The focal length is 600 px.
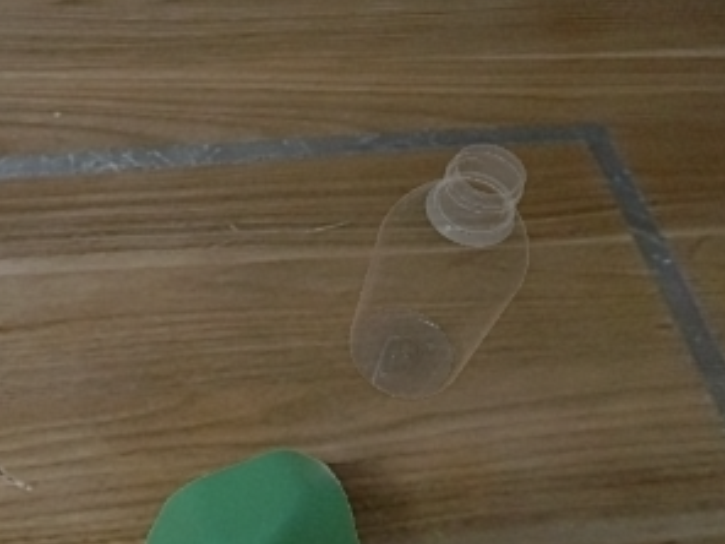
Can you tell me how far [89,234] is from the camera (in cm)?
33.8

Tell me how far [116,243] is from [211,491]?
0.618 ft

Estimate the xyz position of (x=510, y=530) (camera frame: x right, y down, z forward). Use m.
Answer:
(0.064, 0.121, 0.286)

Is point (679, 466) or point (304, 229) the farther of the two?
point (304, 229)

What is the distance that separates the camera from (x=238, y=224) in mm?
360

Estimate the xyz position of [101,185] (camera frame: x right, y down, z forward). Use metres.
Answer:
(-0.168, -0.054, 0.360)

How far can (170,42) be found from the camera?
17.46 inches

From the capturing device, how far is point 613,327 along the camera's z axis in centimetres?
36.1

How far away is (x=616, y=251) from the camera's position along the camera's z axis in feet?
1.291

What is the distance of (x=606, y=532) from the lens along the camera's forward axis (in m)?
0.293

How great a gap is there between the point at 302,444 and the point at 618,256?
22.7 cm

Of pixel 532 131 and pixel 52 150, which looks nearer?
pixel 52 150

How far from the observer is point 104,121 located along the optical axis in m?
0.390

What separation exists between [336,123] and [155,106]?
12.5 centimetres

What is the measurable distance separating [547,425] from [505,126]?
0.711 feet

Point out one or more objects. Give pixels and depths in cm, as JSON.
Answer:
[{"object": "green faceted block", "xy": [229, 532], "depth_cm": 18.0}, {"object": "clear bottle", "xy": [400, 332], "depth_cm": 25.7}]

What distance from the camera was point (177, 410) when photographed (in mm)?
288
